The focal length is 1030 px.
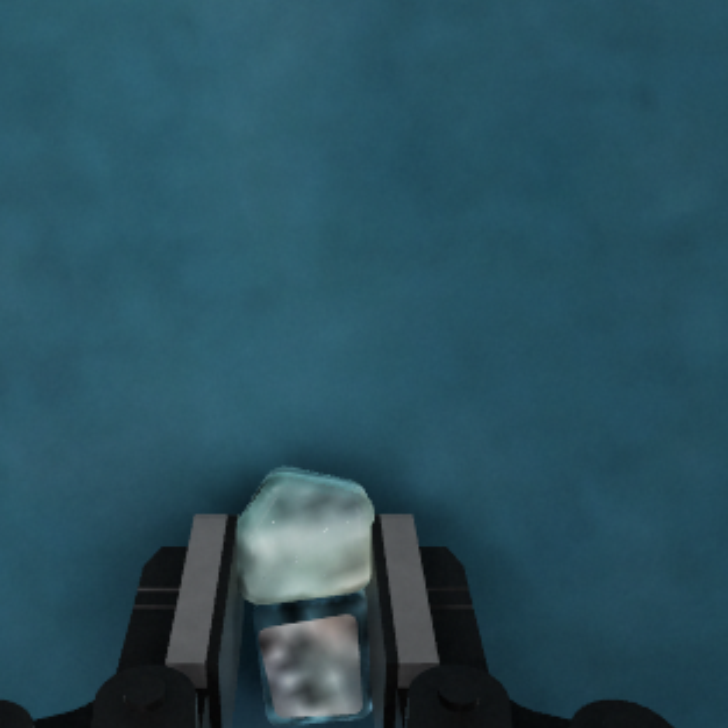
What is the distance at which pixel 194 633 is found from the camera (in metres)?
0.13

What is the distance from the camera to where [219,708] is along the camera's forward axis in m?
0.13

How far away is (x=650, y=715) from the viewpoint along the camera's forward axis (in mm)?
117

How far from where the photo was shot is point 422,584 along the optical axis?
140 millimetres

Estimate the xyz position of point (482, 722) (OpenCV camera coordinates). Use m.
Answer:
(0.014, 0.041, 0.115)

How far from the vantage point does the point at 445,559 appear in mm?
153

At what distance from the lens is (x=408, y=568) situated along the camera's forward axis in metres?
0.14

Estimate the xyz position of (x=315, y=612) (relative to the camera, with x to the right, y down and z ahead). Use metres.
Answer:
(-0.007, 0.038, 0.154)

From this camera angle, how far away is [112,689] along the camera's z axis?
0.12m

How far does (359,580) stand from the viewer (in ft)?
0.50

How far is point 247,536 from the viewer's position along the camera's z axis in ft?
0.50

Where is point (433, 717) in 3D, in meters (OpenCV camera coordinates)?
(0.008, 0.041, 0.116)
